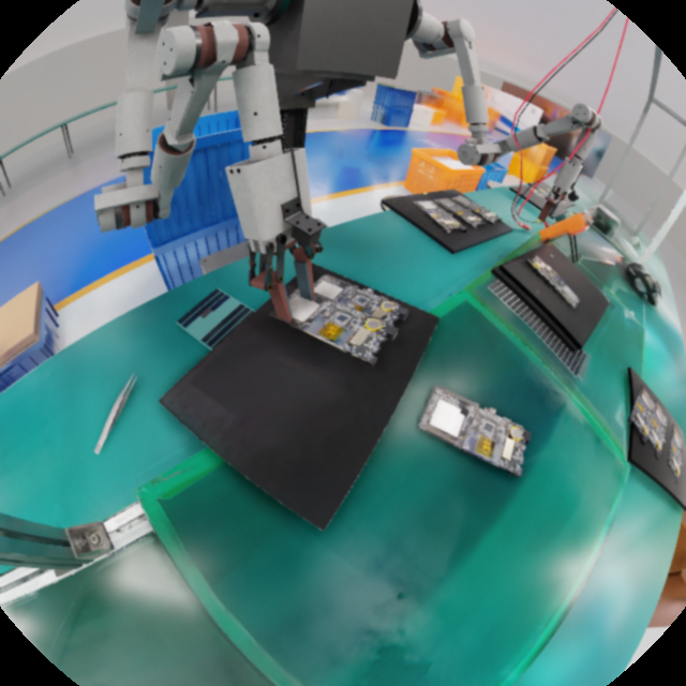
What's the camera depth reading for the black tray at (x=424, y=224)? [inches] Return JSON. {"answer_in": 26.2}
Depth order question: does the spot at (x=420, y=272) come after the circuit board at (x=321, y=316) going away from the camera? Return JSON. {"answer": true}
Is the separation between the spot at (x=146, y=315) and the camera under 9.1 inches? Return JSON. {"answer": false}
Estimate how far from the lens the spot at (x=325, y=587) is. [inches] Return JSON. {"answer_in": 9.0}
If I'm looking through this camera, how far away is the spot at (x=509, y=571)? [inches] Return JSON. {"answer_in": 9.5}
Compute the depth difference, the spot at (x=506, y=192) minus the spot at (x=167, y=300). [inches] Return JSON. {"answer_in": 22.8}
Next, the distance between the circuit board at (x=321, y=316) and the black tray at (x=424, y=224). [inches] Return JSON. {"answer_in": 17.3}
